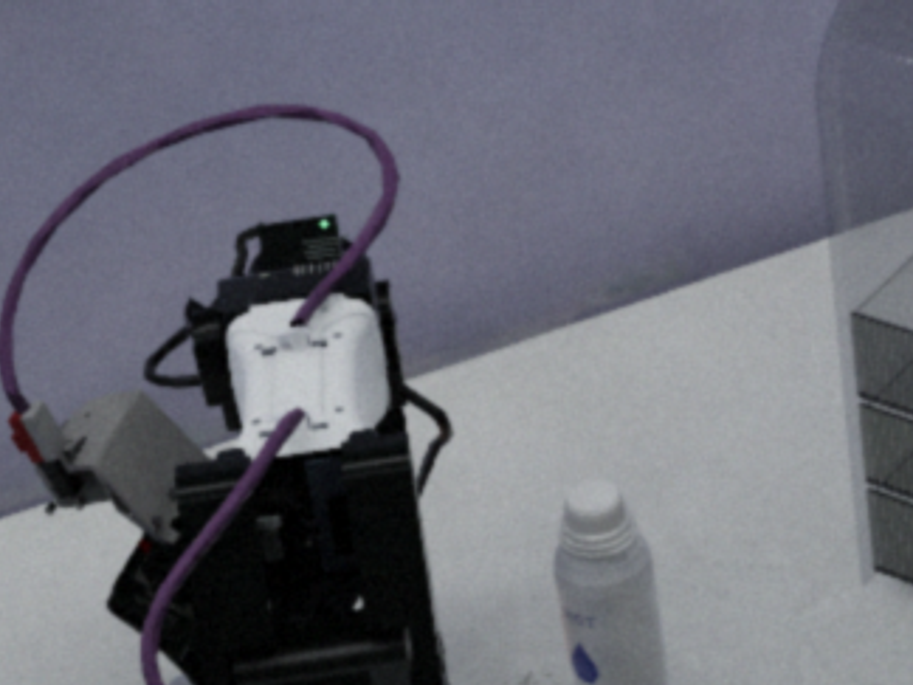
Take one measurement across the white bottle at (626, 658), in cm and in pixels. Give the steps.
True size ≈ 4.4 cm
Opposite edges: (569, 668), (664, 653)
Apparent size = sqrt((664 - 569)^2 + (668 - 653)^2) = 96 px
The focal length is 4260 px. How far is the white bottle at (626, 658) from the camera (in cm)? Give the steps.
Depth = focal length * true size / apparent size = 4260 * 4.4 / 96 = 195.2 cm
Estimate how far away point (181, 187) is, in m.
2.160
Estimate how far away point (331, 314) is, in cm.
177.8
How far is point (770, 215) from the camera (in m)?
2.314
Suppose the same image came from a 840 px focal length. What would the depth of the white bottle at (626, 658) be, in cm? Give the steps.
Depth = focal length * true size / apparent size = 840 * 4.4 / 96 = 38.5 cm
